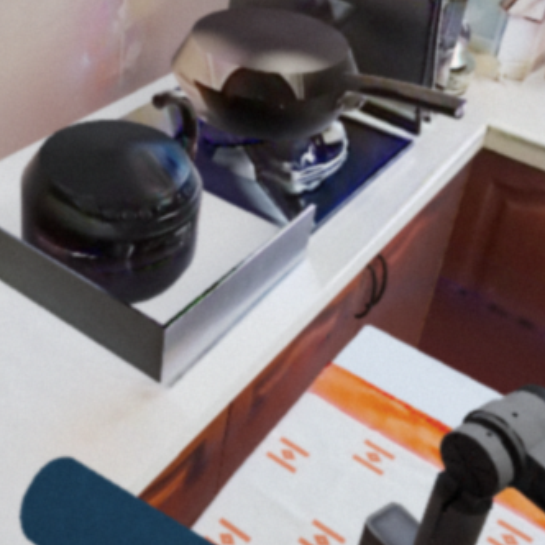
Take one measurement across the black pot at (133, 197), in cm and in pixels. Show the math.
Actual size: about 23.9 cm
Opposite edges: (21, 201), (201, 195)
Size in the image = sqrt((201 - 21)^2 + (201 - 195)^2) = 180 px
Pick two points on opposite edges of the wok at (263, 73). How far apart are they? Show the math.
Actual size: about 41.6 cm
Opposite edges: (171, 65), (433, 89)
Size in the image = sqrt((433 - 171)^2 + (89 - 65)^2) = 263 px
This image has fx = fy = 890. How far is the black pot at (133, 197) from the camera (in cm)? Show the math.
Distance = focal length * actual size / size in the image = 890 * 23.9 / 180 = 118.2 cm
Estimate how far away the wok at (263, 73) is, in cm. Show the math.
Distance = focal length * actual size / size in the image = 890 * 41.6 / 263 = 140.8 cm
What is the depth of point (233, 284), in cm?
114.6
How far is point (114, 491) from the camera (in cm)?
41.1
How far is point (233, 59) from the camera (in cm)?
138.8
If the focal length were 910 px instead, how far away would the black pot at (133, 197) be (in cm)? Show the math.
Distance = focal length * actual size / size in the image = 910 * 23.9 / 180 = 120.8 cm
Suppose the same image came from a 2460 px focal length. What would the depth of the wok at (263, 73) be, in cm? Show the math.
Distance = focal length * actual size / size in the image = 2460 * 41.6 / 263 = 389.1 cm
